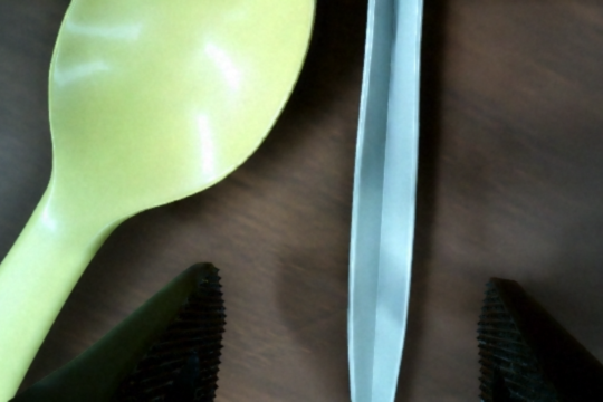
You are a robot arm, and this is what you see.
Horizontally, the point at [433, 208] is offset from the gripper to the right.
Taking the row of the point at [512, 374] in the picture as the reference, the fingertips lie above it.
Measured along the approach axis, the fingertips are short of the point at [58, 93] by 0.008 m.
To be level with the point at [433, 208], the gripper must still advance 0.013 m.
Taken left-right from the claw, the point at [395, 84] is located 0.006 m to the right.
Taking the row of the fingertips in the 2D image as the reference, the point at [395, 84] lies above it.
